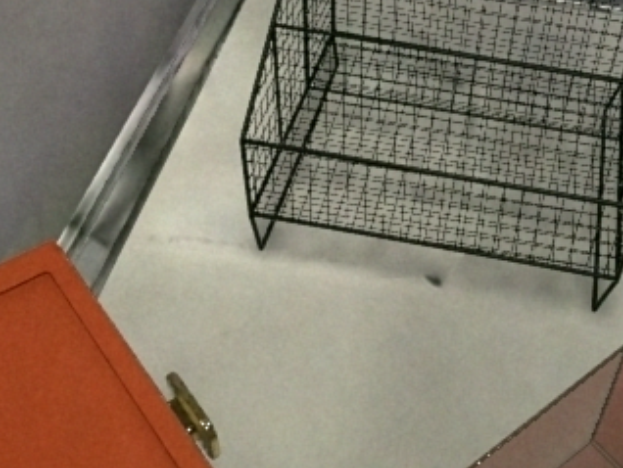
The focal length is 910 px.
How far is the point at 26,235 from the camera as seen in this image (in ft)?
2.420

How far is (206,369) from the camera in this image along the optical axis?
0.609 metres

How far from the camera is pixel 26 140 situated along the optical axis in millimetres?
708

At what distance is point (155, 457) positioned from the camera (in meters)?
0.312

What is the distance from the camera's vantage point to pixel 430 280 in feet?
2.140

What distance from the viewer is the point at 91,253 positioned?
2.269 feet

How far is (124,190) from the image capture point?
0.733 metres

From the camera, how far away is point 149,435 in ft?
1.039
